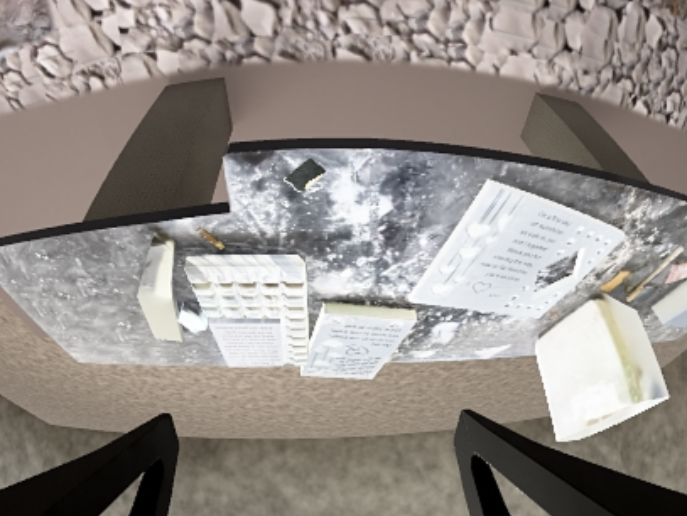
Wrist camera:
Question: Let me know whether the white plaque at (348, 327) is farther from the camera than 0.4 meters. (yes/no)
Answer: yes

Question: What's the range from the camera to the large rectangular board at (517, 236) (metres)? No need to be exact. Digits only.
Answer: 0.48

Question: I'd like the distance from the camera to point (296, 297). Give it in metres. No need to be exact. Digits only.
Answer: 0.54

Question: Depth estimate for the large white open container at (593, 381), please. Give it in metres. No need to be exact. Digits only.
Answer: 0.57

